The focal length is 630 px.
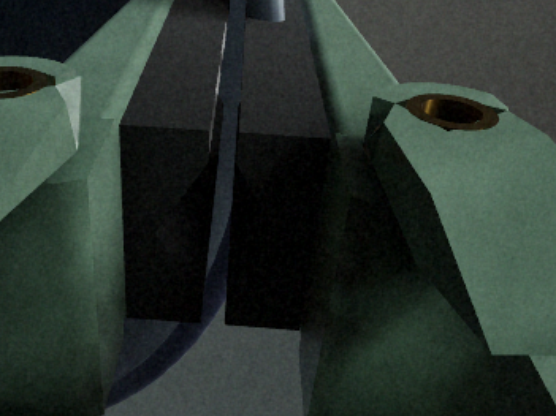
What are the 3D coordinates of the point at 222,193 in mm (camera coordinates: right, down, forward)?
(-11, -3, 121)

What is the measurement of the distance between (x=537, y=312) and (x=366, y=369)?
2.2cm

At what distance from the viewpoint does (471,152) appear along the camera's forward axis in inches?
1.50

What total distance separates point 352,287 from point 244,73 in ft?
0.090

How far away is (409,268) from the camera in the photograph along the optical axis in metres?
0.044

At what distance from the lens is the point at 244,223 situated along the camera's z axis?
68 mm

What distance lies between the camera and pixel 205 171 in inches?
3.07

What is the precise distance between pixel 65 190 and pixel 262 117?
2.0 cm

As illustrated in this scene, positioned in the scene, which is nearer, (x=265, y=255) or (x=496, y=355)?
(x=496, y=355)

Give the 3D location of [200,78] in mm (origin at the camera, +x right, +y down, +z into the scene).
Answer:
(-8, -13, 61)

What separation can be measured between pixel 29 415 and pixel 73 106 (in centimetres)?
2.7

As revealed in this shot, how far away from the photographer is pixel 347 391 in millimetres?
50

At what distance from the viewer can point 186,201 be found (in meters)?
0.067

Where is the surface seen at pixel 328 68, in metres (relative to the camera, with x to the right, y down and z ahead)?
(0.005, -0.014, 0.064)

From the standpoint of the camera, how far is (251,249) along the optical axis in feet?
0.205

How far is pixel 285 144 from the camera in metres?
0.052

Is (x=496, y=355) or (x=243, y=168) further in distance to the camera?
(x=243, y=168)

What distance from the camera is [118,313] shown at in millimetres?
56

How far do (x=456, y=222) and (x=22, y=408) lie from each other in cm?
3.9
